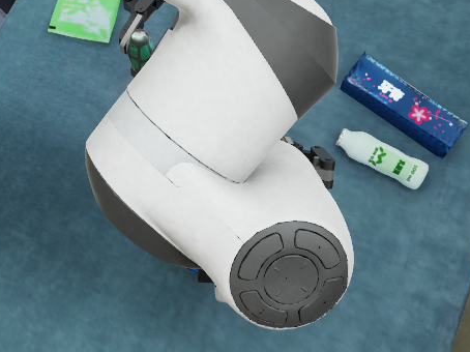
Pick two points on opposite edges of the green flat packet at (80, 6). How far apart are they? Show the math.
True size ≈ 8.9 cm
Edges: (57, 1), (116, 15)
Apparent size = √((116 - 57)² + (15 - 1)²) = 61 px
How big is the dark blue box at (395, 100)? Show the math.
True size ≈ 16.1 cm
Edges: (351, 69), (455, 142)
Apparent size = √((455 - 351)² + (142 - 69)²) = 127 px
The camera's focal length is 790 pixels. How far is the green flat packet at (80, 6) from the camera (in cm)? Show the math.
Distance from the camera = focal length × true size / apparent size = 790 × 8.9 / 61 = 115.3 cm
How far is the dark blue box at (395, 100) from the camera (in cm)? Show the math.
Distance from the camera = focal length × true size / apparent size = 790 × 16.1 / 127 = 100.1 cm
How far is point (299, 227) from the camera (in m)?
0.439
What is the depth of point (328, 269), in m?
0.446
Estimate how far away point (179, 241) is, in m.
0.472
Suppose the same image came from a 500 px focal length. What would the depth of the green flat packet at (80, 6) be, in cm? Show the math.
Distance from the camera = focal length × true size / apparent size = 500 × 8.9 / 61 = 73.0 cm
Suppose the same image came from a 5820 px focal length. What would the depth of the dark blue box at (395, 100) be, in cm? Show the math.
Distance from the camera = focal length × true size / apparent size = 5820 × 16.1 / 127 = 737.8 cm
